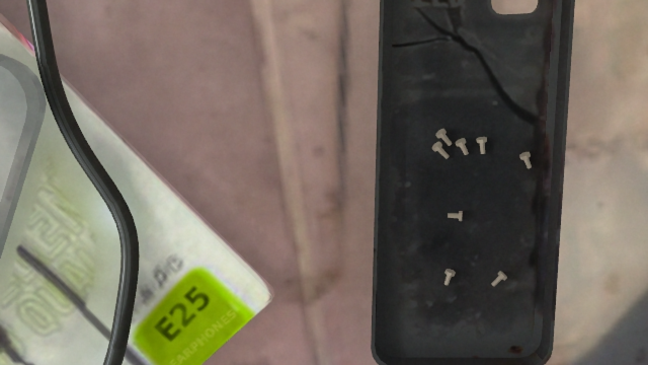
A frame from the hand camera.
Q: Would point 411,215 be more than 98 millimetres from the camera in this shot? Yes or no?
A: yes
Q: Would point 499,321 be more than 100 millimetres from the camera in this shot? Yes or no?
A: yes
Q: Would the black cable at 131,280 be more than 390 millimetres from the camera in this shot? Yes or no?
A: no
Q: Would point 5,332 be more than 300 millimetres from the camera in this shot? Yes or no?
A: no
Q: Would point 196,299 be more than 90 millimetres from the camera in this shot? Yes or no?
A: yes
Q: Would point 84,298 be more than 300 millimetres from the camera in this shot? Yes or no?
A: no
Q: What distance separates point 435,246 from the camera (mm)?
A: 203
